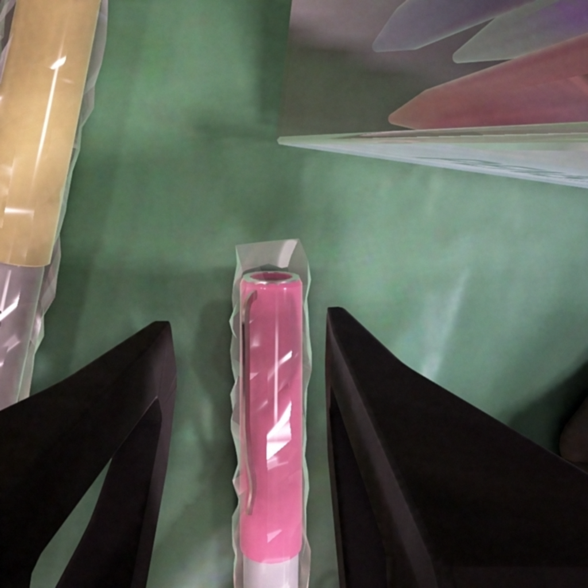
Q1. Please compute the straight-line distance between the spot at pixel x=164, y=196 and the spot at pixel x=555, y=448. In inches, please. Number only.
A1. 4.4

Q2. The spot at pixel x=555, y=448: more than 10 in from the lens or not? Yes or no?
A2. No

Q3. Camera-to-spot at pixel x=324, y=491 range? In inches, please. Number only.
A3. 5.7

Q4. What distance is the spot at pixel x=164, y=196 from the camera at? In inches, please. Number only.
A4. 4.8

